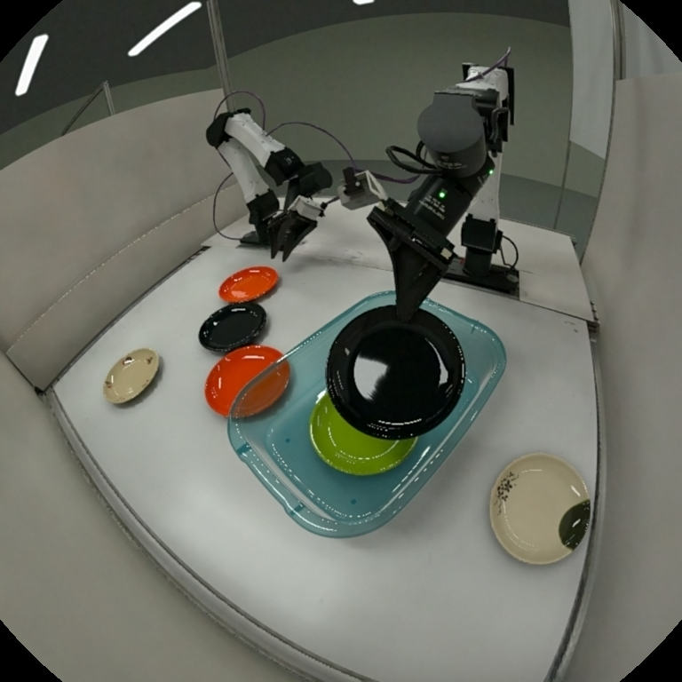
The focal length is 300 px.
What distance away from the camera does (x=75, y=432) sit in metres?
0.46

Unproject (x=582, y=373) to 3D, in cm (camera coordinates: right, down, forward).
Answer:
(42.8, 5.8, 41.8)

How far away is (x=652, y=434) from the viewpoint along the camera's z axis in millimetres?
238

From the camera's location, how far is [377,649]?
200mm

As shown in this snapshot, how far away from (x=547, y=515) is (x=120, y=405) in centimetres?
72.8

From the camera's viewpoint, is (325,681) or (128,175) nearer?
(325,681)

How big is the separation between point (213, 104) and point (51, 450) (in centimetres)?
113.7

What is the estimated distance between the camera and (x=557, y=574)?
21.8 centimetres

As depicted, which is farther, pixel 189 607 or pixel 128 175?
pixel 128 175

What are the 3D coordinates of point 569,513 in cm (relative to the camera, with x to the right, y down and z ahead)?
(29.1, 22.0, 26.4)

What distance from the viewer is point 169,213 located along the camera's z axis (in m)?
0.82

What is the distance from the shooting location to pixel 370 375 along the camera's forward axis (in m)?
0.33

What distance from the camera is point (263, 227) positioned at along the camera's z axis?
823 millimetres

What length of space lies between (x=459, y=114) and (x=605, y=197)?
70.6 centimetres

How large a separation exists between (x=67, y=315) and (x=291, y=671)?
3.022 feet

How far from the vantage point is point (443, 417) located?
11.11 inches
